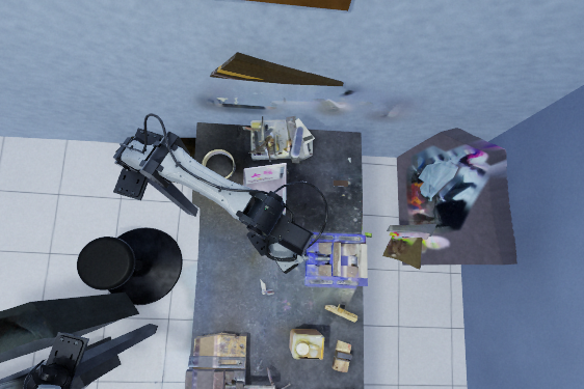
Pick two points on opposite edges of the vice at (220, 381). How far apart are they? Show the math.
Actual span ≈ 15.3 cm
Edges: (184, 381), (244, 381)
Span in pixels = 244 - 184 = 60 px
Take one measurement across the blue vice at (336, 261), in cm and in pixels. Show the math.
Actual span ≈ 15.8 cm
Edges: (336, 285), (337, 233)
Span in pixels = sqrt((337 - 336)^2 + (285 - 233)^2) = 52 px
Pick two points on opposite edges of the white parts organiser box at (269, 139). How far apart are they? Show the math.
Actual span ≈ 12.7 cm
Edges: (269, 120), (271, 159)
Span in pixels = sqrt((271 - 269)^2 + (159 - 120)^2) = 39 px
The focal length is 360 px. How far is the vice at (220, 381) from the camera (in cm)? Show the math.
Distance = focal length * actual span / span in pixels = 360 * 15.3 / 60 = 91.8 cm
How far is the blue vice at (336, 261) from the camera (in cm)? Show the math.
Distance = focal length * actual span / span in pixels = 360 * 15.8 / 52 = 109.4 cm
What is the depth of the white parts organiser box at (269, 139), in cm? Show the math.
Distance = focal length * actual span / span in pixels = 360 * 12.7 / 39 = 117.2 cm
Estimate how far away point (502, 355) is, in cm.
166.3
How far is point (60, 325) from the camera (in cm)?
118.5
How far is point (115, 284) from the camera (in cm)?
138.1
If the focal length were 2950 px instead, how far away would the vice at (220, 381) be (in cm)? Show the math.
Distance = focal length * actual span / span in pixels = 2950 * 15.3 / 60 = 752.2 cm
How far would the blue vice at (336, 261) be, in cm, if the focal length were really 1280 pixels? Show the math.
Distance = focal length * actual span / span in pixels = 1280 * 15.8 / 52 = 388.9 cm
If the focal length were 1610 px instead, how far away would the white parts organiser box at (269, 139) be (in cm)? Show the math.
Distance = focal length * actual span / span in pixels = 1610 * 12.7 / 39 = 524.3 cm
